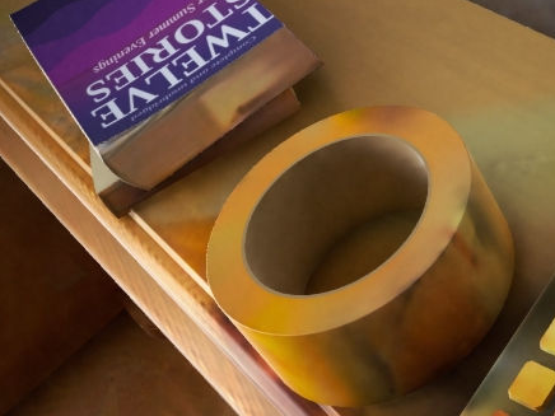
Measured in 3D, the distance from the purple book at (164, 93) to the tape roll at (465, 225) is 19.3 cm.
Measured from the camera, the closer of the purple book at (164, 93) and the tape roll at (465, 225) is the tape roll.
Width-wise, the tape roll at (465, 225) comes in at 10.4 cm.
